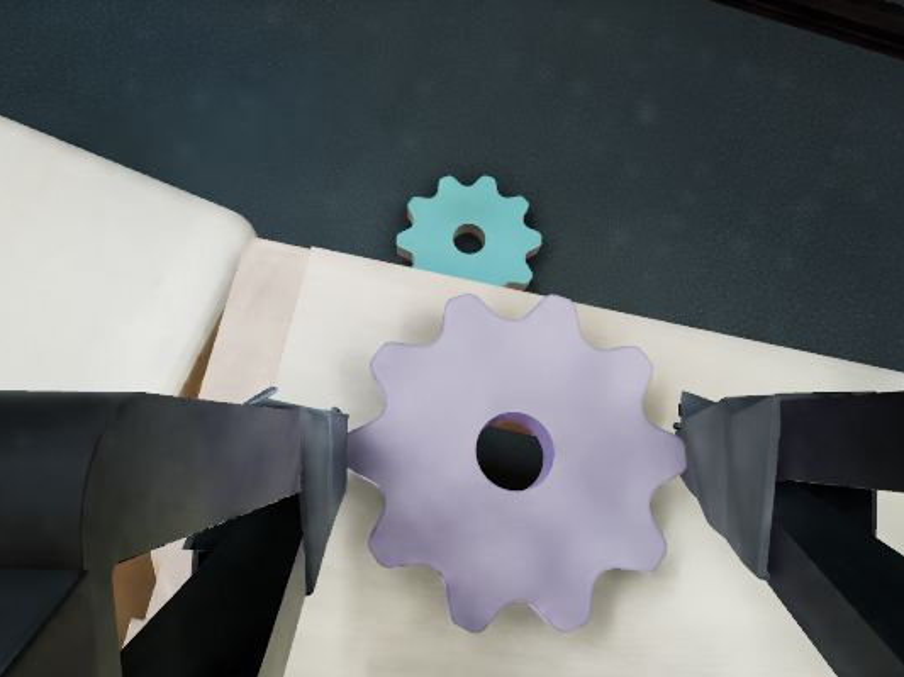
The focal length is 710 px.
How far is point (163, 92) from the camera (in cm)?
28.8
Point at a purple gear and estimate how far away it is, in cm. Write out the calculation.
Location: (438, 396)
Endpoints: (348, 464), (686, 464)
Apparent size = 686 - 348 = 338 px
True size ≈ 5.2 cm
Depth = focal length * true size / apparent size = 710 * 5.2 / 338 = 10.9 cm
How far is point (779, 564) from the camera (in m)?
0.088
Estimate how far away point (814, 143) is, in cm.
28.2
